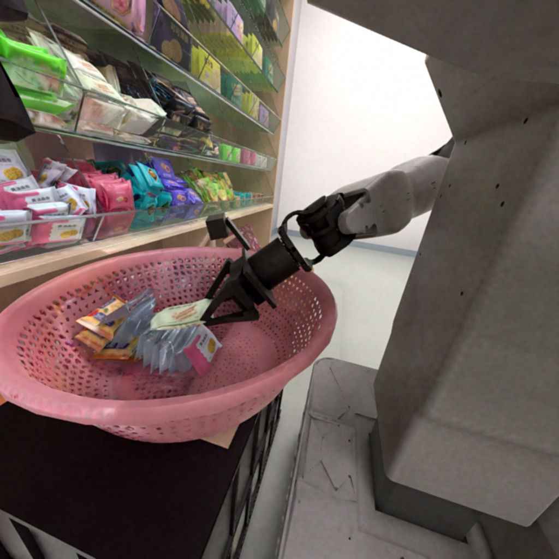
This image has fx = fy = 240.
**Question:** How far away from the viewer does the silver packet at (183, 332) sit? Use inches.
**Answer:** ~15.3 in

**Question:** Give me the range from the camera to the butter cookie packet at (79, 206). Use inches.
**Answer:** ~17.4 in

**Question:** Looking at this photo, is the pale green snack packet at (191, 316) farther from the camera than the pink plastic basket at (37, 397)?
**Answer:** yes

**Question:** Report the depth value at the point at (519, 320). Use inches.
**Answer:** ~7.4 in

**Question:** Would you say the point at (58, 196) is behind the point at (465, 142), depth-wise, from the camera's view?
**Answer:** yes

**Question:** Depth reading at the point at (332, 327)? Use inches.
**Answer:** ~10.9 in

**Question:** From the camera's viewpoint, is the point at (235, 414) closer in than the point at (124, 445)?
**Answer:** yes

